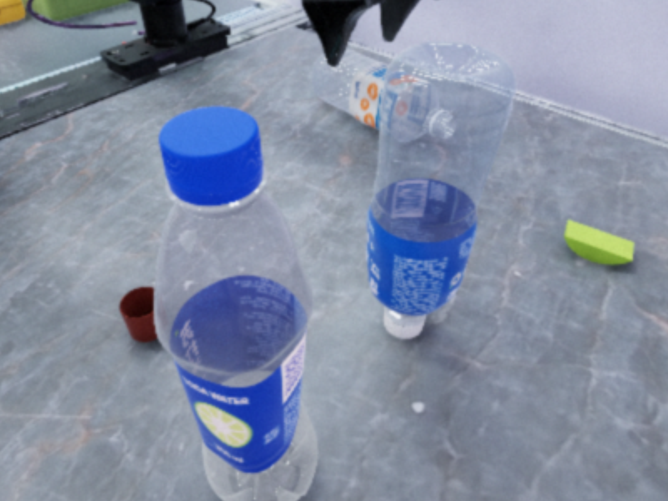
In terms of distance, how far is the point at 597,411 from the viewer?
34.0cm

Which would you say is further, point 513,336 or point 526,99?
point 526,99

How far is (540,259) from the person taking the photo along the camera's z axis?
1.438 ft

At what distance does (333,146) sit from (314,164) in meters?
0.04

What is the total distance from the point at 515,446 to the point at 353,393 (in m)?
0.10

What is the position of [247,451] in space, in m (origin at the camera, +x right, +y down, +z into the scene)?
(-0.039, 0.089, 0.223)

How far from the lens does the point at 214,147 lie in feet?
0.43

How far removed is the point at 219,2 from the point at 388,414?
87.4 centimetres

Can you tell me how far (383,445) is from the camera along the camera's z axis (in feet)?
1.04

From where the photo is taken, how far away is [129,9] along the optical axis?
875mm

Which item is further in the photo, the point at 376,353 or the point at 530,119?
the point at 530,119

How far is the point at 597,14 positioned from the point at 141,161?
58.4 centimetres

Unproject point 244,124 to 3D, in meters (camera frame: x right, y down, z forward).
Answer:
(-0.027, -0.038, 0.141)

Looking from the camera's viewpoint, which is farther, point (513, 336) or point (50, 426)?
point (513, 336)

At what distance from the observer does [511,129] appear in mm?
595

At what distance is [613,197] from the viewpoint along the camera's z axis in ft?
1.66

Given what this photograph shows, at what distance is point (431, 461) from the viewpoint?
31.2cm
